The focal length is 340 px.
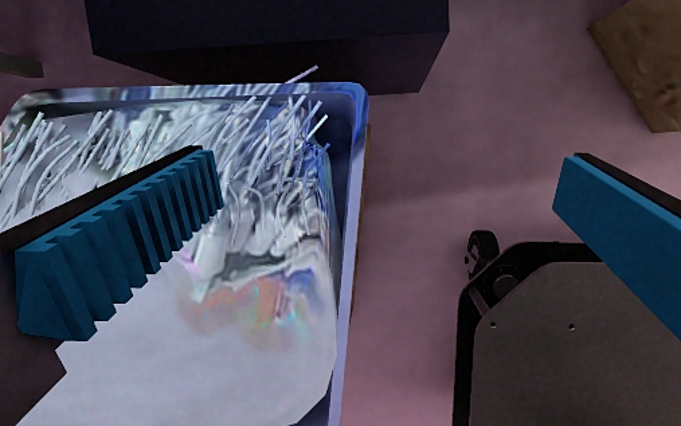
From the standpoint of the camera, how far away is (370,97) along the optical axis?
915 mm

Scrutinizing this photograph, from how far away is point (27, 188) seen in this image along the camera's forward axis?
515mm

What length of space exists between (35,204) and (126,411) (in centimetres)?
30.2

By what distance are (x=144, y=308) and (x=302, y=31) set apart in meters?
0.42

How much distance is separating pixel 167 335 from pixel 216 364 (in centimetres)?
7.7

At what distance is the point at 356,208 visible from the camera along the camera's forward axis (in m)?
0.47

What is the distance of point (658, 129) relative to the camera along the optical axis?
0.78 m

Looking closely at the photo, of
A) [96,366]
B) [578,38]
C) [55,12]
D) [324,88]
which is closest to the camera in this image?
[324,88]

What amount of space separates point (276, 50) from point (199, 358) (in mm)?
447

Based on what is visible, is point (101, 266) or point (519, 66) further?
point (519, 66)

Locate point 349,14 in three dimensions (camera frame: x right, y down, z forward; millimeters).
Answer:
(20, -276, 452)

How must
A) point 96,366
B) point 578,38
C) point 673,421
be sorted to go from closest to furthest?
point 96,366
point 673,421
point 578,38

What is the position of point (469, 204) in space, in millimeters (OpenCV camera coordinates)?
(386, -25, 923)

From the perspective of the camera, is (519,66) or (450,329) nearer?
(519,66)

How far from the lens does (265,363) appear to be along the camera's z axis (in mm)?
503

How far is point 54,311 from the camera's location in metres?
0.06

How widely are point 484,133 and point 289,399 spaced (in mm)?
779

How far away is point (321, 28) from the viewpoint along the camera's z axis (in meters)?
0.46

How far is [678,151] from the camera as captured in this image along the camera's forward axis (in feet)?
2.63

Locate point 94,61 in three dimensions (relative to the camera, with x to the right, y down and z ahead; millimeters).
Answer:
(-652, -422, 1016)

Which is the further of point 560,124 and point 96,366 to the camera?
point 560,124

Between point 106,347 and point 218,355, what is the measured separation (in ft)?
0.47

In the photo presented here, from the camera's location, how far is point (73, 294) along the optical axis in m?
0.06
